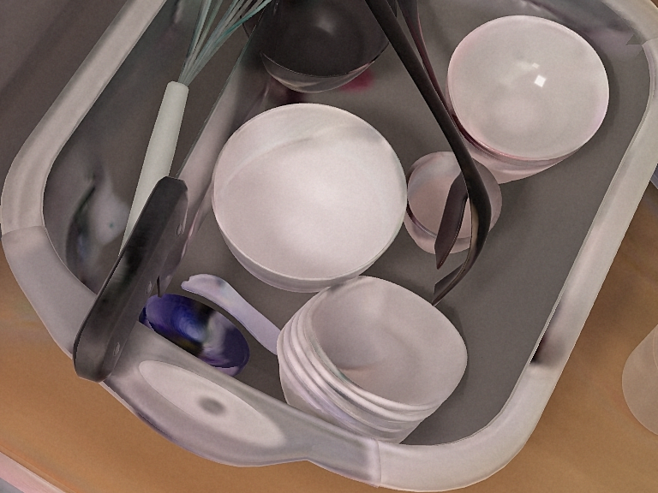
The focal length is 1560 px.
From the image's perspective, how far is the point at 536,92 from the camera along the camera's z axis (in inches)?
35.36

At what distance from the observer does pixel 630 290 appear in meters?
0.92

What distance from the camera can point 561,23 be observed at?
902 millimetres

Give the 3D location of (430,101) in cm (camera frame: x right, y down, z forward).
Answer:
(5.5, -7.9, 85.0)

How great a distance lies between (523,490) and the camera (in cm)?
86.5

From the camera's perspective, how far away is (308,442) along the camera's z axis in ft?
2.43

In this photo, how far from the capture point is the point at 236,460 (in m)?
0.74

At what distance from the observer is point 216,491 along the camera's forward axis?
842 mm

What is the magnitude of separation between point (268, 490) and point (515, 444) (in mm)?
157

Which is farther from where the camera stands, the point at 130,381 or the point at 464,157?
the point at 464,157

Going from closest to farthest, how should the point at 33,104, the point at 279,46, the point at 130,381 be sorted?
the point at 130,381 < the point at 33,104 < the point at 279,46

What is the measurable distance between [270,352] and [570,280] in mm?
175

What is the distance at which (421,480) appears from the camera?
74.1 cm

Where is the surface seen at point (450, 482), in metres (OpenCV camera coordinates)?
(0.058, 0.112, 0.743)

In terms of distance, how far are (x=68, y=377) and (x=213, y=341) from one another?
84mm

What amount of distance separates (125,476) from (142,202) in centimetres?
14.9

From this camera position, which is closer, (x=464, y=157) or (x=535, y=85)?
(x=464, y=157)
